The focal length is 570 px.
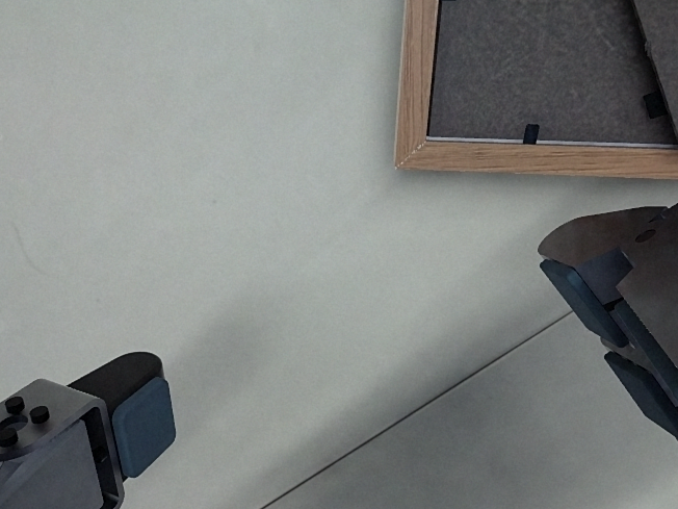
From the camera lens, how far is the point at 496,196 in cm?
21.7

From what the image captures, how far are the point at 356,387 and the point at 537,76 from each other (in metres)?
0.145

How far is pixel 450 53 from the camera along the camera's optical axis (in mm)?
176

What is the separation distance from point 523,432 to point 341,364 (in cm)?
8.6

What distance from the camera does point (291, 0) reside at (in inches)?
7.80

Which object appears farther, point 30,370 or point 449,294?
point 30,370

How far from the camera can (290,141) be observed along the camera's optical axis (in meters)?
0.215

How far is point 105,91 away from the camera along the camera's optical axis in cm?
21.3

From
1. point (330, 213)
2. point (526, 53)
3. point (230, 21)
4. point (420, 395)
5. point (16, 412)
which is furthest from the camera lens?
point (420, 395)

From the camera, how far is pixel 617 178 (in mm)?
212

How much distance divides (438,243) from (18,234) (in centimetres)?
17.6

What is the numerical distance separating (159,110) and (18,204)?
7.6 cm

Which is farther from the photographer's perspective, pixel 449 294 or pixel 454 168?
pixel 449 294

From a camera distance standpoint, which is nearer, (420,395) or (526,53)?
(526,53)

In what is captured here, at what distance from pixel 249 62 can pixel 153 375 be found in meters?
0.118

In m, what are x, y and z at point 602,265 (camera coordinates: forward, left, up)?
(0.124, -0.056, -0.003)

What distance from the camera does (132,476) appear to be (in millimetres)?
140

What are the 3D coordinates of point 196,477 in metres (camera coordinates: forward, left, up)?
(0.277, 0.072, -0.111)

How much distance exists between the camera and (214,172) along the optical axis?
0.221 m

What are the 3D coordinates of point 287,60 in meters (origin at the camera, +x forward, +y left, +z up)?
(0.205, 0.019, 0.069)

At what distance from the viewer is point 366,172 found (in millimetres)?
218

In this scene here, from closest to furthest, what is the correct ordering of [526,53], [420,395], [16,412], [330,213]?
[16,412] < [526,53] < [330,213] < [420,395]

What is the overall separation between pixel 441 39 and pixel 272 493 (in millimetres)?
219
